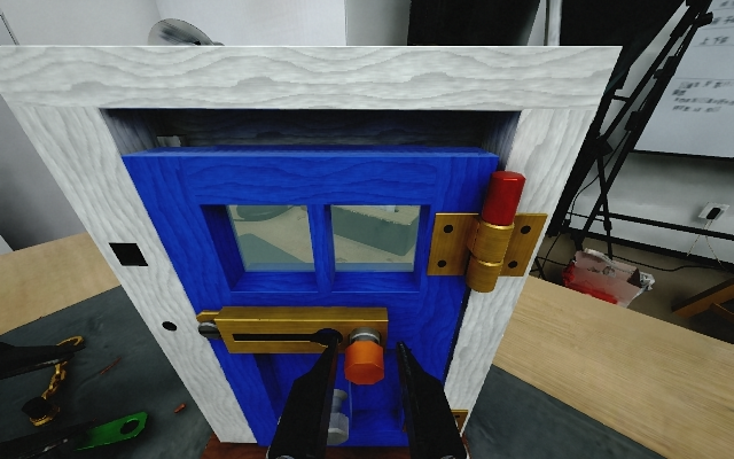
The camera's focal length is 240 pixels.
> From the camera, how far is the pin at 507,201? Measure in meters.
About 0.094 m.
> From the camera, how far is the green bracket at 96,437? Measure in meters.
About 0.240 m.
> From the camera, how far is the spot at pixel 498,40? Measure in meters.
About 0.659 m.
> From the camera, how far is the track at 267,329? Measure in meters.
About 0.135 m.
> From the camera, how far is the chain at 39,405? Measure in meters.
About 0.247 m.
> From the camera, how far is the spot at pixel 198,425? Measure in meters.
About 0.259 m.
